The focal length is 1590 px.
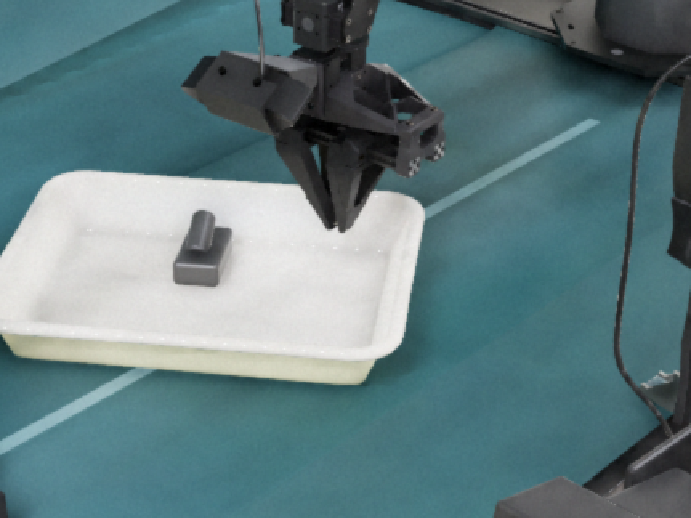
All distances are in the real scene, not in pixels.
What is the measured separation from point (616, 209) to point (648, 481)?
0.733 m

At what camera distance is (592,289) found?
1.167 metres

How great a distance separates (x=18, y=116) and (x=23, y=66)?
0.175 ft

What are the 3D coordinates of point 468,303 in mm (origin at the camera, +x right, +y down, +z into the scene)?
(89, 32, 1149)

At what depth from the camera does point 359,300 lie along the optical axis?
1150 mm

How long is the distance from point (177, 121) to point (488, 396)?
484mm

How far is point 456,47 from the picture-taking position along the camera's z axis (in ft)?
5.103

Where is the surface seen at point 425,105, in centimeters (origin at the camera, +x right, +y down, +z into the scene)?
(5.5, -10.5, 108.5)

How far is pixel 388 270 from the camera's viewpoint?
117.5 centimetres

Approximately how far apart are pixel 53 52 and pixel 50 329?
0.493 m

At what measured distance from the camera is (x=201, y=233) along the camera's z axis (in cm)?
116.6

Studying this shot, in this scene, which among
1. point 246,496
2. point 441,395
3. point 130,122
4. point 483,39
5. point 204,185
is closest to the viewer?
point 246,496

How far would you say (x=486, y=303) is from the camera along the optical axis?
45.25 inches

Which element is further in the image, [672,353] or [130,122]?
[130,122]

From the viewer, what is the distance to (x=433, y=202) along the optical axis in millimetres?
1279

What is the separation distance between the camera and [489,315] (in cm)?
113.7

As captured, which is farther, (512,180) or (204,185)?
(512,180)
